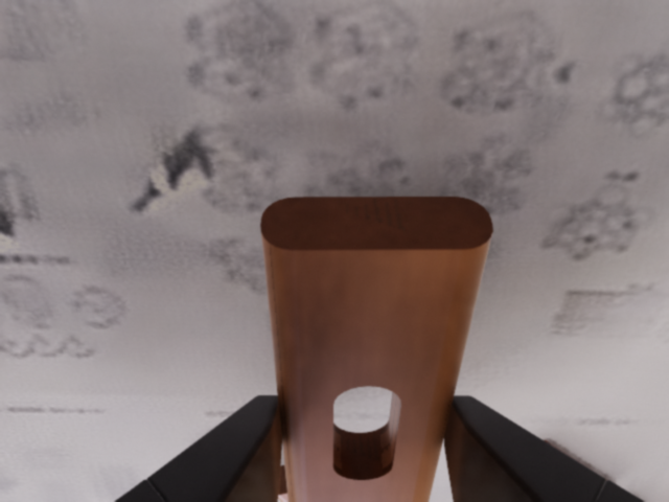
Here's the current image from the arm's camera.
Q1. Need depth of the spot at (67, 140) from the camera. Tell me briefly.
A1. Roughly 0.117 meters from the viewpoint.

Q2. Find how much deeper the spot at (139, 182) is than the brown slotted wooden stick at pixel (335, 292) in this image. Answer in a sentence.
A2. The spot at (139, 182) is 0.038 meters farther back.

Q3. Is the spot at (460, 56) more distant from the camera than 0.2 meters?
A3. no

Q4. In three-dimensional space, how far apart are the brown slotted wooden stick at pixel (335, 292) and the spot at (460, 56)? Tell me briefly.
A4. About 0.046 meters.

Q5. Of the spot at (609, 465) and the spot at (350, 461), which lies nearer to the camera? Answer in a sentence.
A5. The spot at (350, 461) is the nearer one.

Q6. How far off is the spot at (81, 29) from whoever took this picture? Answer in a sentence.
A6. The camera is 0.103 meters from the spot at (81, 29).

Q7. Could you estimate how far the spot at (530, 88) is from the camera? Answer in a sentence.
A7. It's about 0.110 meters away.

